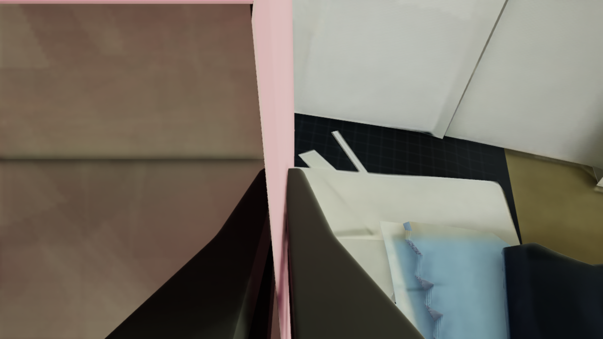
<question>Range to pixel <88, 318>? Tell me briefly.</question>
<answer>18.2 centimeters or so.</answer>
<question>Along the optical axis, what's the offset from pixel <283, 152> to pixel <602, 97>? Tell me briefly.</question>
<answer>26.1 centimeters more distance.</answer>
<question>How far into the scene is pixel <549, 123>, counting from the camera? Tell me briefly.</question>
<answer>Approximately 38.1 centimeters.</answer>
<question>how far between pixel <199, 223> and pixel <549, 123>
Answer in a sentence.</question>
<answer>I'd say 28.3 centimeters.</answer>
